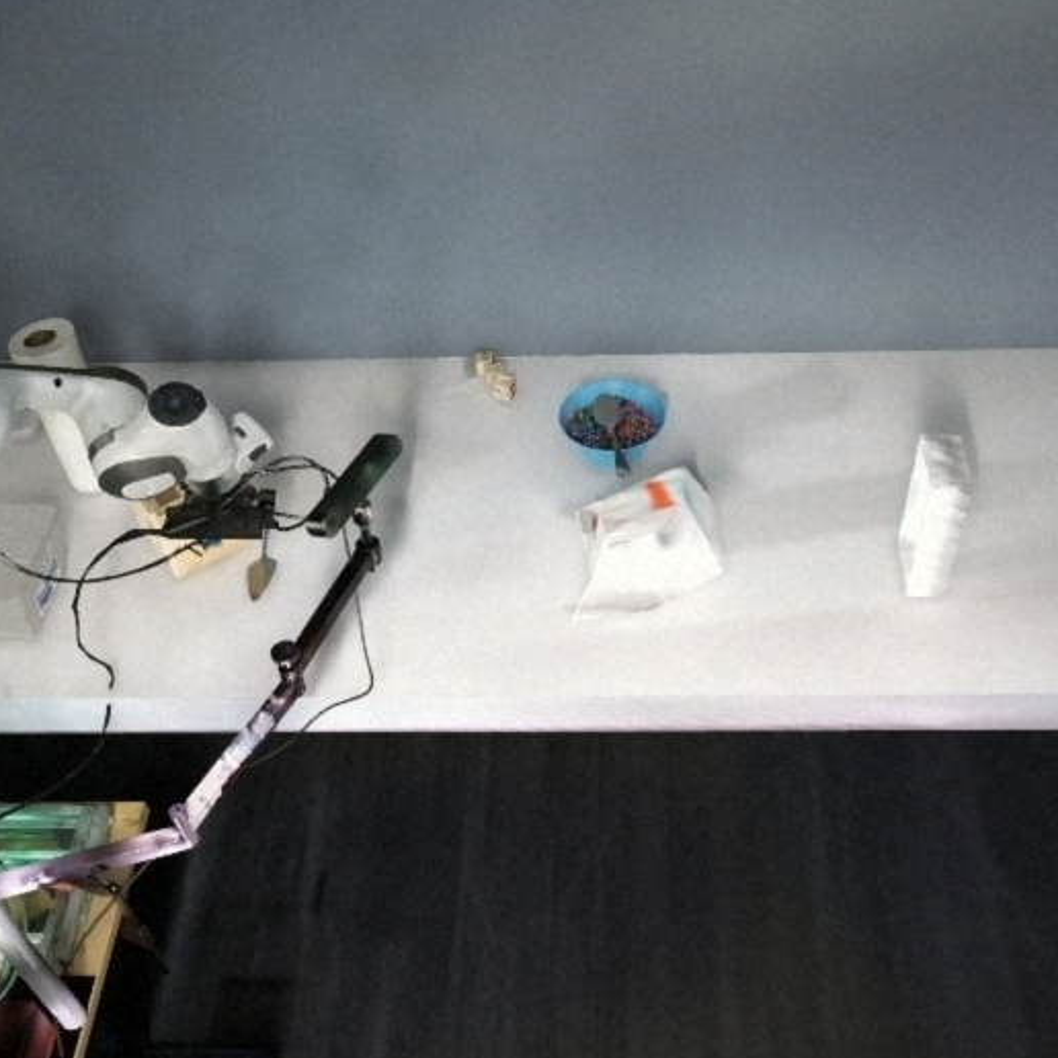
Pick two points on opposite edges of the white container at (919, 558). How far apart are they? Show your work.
Actual size ≈ 25.1 cm
Edge pixels: (916, 596), (952, 432)
Size in the image = √((952 − 916)² + (596 − 432)²) = 168 px
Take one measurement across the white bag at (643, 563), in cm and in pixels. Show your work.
Actual size ≈ 19.3 cm
Edge pixels: (611, 494), (662, 604)
Size in the image = √((662 − 611)² + (604 − 494)²) = 121 px
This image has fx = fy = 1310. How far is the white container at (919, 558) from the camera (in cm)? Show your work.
Distance = focal length × actual size ÷ size in the image = 1310 × 25.1 ÷ 168 = 195.7 cm
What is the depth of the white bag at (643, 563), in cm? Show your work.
Distance = focal length × actual size ÷ size in the image = 1310 × 19.3 ÷ 121 = 209.0 cm
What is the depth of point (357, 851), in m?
2.94
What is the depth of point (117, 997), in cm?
274.3
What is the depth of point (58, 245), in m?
2.19
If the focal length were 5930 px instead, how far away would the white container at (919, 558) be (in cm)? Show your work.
Distance = focal length × actual size ÷ size in the image = 5930 × 25.1 ÷ 168 = 886.0 cm
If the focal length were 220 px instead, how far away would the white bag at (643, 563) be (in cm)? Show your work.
Distance = focal length × actual size ÷ size in the image = 220 × 19.3 ÷ 121 = 35.1 cm
